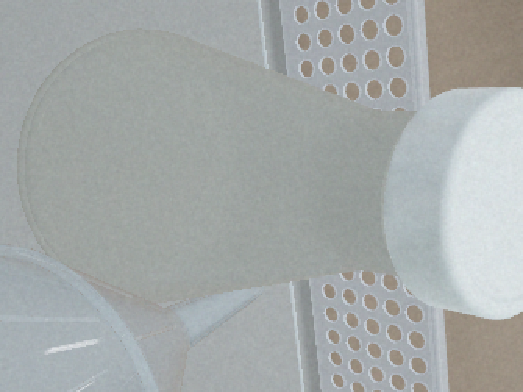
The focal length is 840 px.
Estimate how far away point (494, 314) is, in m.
0.194
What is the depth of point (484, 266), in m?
0.190
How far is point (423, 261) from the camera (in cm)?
18.6
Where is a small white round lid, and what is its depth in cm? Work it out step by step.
Pixel: (498, 178)
Opposite edges: (480, 87), (480, 316)
Span in pixels = 316 - 87 = 229 px
True span ~ 5.2 cm
Distance from the camera = focal length * true span / span in pixels = 840 * 5.2 / 229 = 19.1 cm
